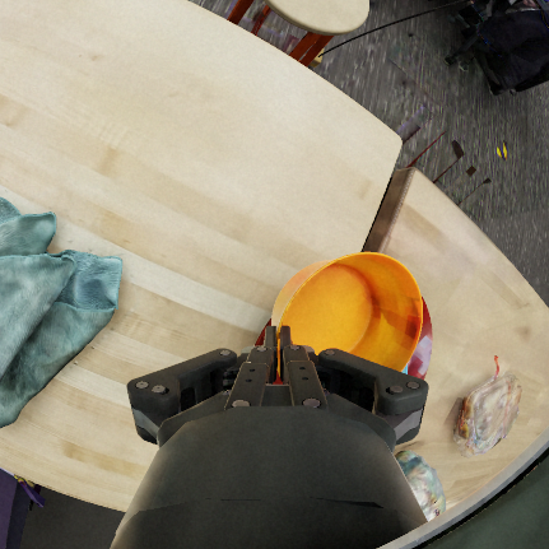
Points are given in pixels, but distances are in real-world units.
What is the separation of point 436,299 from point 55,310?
466 mm

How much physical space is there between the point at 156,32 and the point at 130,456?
46.0cm

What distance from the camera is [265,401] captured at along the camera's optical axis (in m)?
0.117

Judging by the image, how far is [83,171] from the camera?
245 millimetres

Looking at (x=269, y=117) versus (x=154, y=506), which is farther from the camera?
(x=269, y=117)

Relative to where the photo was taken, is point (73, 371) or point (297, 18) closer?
point (73, 371)

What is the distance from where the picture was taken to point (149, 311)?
29.0cm

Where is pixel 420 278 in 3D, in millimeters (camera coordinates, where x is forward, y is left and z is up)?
(402, -198, -8)

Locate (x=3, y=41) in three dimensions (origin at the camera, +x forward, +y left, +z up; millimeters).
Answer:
(178, 286, 229)

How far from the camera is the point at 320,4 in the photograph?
22.57 inches

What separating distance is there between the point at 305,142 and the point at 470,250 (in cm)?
32.0

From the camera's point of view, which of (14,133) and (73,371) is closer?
(14,133)

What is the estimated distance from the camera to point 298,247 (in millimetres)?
331

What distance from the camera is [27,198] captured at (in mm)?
229

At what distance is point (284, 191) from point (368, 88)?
4.652 ft

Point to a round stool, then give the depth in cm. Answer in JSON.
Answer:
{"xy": [336, 5], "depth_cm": 58.7}

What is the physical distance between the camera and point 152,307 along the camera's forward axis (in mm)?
290

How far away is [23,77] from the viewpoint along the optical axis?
20.0 centimetres

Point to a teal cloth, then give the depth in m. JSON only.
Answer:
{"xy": [5, 327], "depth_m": 0.208}
